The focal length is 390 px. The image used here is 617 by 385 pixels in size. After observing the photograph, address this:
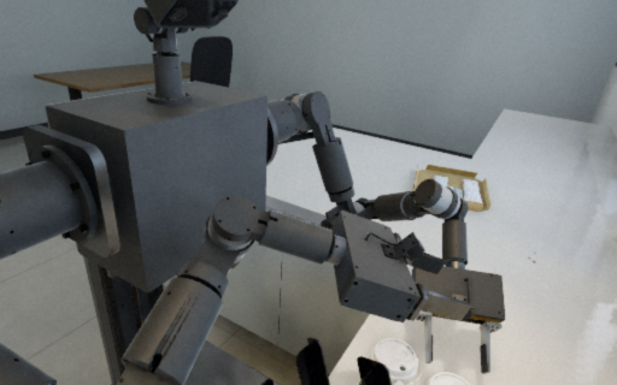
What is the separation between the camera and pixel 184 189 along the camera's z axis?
573 millimetres

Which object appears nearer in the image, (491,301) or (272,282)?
(491,301)

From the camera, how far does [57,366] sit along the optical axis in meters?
1.573

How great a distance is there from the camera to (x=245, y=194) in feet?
2.322

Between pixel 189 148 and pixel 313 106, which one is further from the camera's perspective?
pixel 313 106

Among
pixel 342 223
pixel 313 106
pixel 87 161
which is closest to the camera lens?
pixel 87 161

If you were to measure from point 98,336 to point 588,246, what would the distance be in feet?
6.309

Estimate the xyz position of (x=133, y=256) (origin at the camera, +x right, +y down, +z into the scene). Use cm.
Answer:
(-25.0, 9.2, 55.2)

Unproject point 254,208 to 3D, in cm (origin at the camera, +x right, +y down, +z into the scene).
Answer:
(-6.7, 2.0, 48.7)

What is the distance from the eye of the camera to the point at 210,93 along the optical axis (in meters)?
0.670

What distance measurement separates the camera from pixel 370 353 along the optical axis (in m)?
0.748

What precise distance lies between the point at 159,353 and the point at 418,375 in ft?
1.692

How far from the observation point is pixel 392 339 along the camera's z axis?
757 millimetres

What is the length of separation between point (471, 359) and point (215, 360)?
0.826m

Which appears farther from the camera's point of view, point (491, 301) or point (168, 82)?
point (491, 301)

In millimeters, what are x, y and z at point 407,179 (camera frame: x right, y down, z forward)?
(393, -50, 1533)

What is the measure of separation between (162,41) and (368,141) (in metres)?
1.482

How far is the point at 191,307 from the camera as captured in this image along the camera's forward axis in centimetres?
40.2

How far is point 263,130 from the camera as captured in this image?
70.1 cm

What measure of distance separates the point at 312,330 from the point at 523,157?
131.0 centimetres

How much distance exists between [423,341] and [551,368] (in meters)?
0.239

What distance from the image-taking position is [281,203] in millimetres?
1309

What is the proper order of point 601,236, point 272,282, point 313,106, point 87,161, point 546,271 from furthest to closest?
1. point 272,282
2. point 601,236
3. point 546,271
4. point 313,106
5. point 87,161
